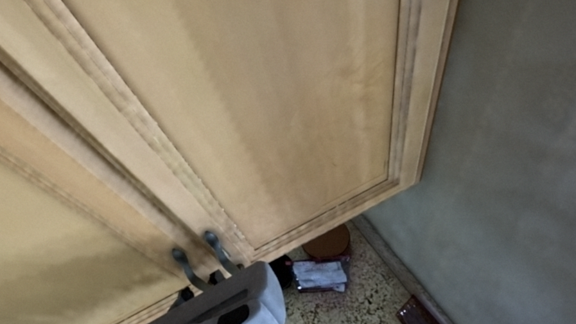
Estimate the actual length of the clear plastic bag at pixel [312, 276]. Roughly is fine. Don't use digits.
Eighteen centimetres

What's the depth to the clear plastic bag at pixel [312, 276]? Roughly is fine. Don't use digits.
Eighty-four centimetres

